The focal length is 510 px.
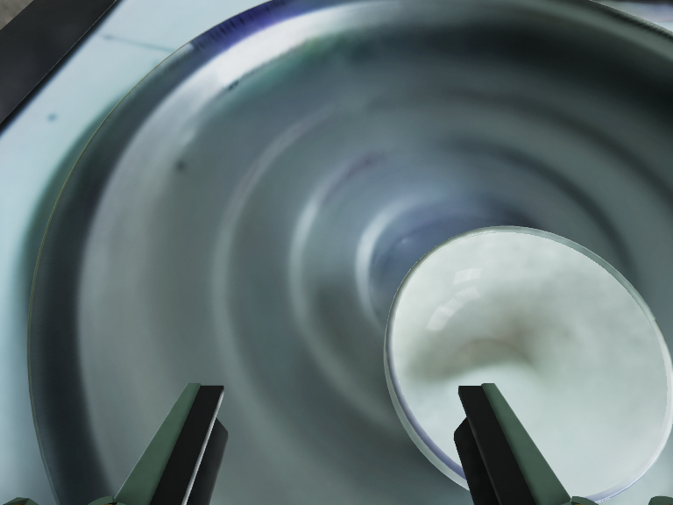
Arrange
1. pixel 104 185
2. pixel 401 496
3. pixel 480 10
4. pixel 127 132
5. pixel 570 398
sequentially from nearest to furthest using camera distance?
pixel 401 496
pixel 570 398
pixel 104 185
pixel 127 132
pixel 480 10

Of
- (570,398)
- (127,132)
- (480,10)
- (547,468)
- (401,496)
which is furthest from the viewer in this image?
(480,10)

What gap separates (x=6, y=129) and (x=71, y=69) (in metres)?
0.076

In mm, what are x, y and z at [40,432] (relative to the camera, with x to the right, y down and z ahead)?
(-138, 84, 236)

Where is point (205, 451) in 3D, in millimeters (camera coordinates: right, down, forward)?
(-40, 60, 154)

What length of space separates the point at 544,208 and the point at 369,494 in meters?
0.243

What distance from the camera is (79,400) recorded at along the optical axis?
250mm

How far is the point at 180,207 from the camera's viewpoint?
346 millimetres

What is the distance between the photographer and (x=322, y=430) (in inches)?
11.21

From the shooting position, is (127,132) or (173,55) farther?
(173,55)

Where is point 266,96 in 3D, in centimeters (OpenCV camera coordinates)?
(-5.5, -12.5, 40.4)

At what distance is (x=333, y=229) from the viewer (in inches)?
14.59

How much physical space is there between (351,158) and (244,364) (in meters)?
0.185

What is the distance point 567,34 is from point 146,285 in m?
0.385

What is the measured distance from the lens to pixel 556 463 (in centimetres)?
26.9

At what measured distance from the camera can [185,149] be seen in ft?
1.198

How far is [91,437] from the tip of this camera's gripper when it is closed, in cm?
13.8

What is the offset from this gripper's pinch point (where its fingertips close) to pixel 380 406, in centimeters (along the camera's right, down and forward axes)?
(2.5, 4.3, 11.9)

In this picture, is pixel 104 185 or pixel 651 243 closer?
pixel 104 185

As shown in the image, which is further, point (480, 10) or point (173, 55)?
point (480, 10)

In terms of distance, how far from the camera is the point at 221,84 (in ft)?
1.281

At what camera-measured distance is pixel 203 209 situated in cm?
35.1

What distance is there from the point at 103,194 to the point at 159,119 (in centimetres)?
7.2

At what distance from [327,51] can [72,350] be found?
30.3 cm

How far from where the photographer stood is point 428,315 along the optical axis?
31.1cm

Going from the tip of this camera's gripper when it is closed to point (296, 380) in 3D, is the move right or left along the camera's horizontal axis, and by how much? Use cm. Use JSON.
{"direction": "left", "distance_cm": 2.5}

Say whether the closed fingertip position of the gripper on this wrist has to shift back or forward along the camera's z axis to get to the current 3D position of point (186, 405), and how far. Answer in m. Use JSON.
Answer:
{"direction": "back", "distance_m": 0.028}
